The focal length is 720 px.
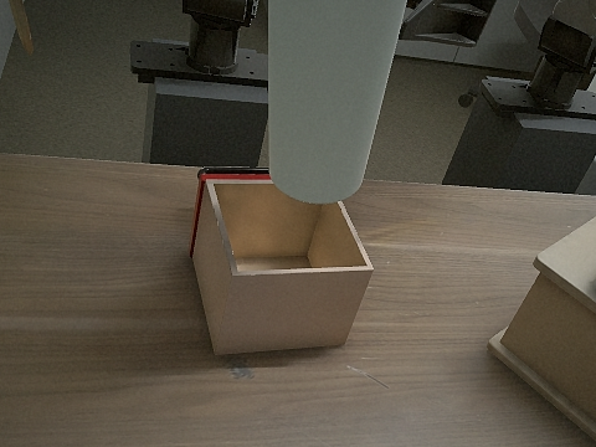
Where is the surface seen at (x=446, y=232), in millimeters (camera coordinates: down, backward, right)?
(10, -766, 158)

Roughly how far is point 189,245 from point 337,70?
26.8 centimetres

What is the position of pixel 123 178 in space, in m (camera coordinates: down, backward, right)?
(-0.045, -0.722, -0.174)

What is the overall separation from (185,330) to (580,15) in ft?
2.173

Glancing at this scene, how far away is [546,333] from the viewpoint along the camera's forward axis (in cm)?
60.0

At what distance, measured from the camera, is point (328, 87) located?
45.0 centimetres

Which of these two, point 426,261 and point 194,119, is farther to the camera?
point 194,119

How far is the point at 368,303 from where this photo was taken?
2.158 ft

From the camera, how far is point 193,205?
0.713 meters

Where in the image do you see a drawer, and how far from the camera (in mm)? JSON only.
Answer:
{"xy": [281, 253], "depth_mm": 674}

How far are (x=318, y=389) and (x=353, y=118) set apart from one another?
0.736 feet

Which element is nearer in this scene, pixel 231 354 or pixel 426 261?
pixel 231 354

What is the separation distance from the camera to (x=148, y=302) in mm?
604

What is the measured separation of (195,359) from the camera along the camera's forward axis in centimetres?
56.9

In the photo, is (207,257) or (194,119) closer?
(207,257)

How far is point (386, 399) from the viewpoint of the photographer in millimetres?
578

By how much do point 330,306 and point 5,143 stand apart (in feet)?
5.930

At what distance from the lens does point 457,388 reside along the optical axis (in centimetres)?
60.2

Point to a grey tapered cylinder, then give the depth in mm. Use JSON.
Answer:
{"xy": [332, 77], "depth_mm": 445}
